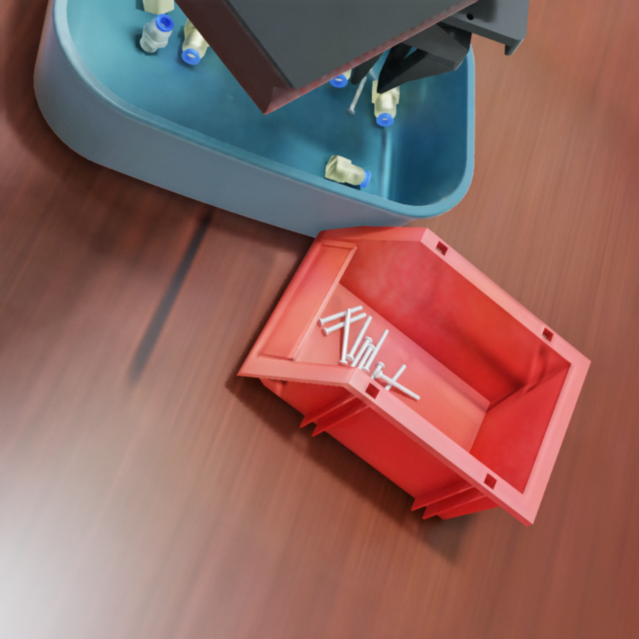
Estimate depth: the beige connector seen at x=352, y=176. (Unit: cm)
Answer: 71.2 cm
Depth comparison between the point at x=369, y=120 and the point at x=300, y=380: which is farther?
Answer: the point at x=369, y=120
Not the pixel distance, the real one: how far is the beige connector seen at x=352, y=176 from the grey push fitting seen at x=158, y=35? (Unit: cm)
Answer: 13.5 cm
From the camera, how far is the grey push fitting seen at x=158, y=35? (Unit: cm)
Answer: 66.7 cm
I'm wondering how far the point at x=210, y=19 is from the point at x=300, y=380. (Unit: cm)
Answer: 34.4 cm
Report the point-to-point distance between the point at x=432, y=456 and the point at x=268, y=15. (Unit: cm)
Answer: 39.3 cm
What's the camera's distance to the point at x=268, y=15? (Unit: cm)
Answer: 25.8 cm
depth of the point at x=210, y=19
(Unit: cm)
Answer: 27.3 cm
